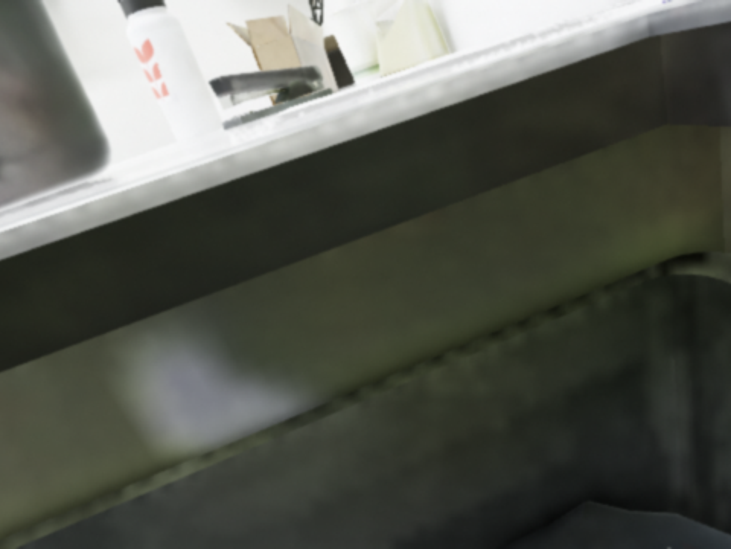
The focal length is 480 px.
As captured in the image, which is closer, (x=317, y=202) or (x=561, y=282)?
(x=317, y=202)

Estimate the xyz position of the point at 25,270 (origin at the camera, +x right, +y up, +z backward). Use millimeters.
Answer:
(-95, 1, -145)

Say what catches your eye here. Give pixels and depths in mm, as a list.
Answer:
- black stapler (303, 81): 657 mm
- white water bottle (168, 66): 876 mm

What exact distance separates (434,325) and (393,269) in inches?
1.89

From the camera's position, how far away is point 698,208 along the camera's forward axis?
311 millimetres

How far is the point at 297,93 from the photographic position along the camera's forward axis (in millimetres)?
645

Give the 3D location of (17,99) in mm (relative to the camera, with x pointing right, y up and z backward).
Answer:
(-184, 93, -275)

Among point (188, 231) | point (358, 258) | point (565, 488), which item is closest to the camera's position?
point (188, 231)

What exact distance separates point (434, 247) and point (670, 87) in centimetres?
15.3

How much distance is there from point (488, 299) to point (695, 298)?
133 mm

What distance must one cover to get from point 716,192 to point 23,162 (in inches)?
16.67

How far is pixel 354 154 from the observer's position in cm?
14.9

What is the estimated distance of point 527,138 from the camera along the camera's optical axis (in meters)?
0.156

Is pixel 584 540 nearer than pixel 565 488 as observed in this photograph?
Yes

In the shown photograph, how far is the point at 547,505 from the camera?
34.0 centimetres

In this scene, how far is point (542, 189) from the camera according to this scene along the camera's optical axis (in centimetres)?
28.7

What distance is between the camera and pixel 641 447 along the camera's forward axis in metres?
0.341

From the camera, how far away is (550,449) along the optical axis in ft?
1.066
